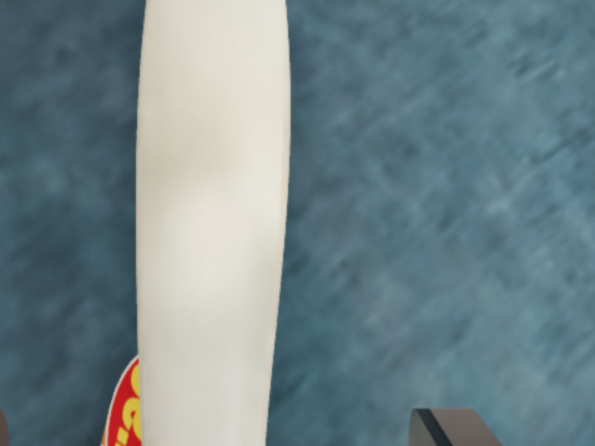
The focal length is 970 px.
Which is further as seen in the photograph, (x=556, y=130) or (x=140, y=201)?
(x=556, y=130)

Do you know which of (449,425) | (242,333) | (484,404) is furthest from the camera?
(484,404)

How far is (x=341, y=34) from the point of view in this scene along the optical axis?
196 mm

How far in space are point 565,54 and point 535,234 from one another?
0.038 meters

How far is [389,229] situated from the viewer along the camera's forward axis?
0.622 ft

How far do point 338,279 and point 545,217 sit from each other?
42 mm

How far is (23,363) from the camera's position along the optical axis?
0.183 metres

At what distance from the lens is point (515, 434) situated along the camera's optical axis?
0.184 metres

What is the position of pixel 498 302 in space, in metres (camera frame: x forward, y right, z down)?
(0.188, 0.038, 0.015)

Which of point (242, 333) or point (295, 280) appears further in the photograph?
point (295, 280)

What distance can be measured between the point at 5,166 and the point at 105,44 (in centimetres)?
3.2

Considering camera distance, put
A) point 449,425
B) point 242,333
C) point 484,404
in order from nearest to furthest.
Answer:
point 449,425, point 242,333, point 484,404

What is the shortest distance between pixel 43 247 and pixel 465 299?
8.2 centimetres

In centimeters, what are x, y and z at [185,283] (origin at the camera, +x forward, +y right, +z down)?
(13.8, -1.6, 0.9)

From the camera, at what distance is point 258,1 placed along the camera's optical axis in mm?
150

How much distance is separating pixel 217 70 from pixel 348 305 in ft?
0.199

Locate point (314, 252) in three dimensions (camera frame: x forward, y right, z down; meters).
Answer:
(0.188, 0.003, 0.006)

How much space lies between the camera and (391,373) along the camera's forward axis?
0.185 m

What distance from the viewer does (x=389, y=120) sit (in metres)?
0.193

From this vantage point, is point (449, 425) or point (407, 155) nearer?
point (449, 425)

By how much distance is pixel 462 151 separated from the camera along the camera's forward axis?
0.193 metres

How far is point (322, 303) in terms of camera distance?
0.613 ft
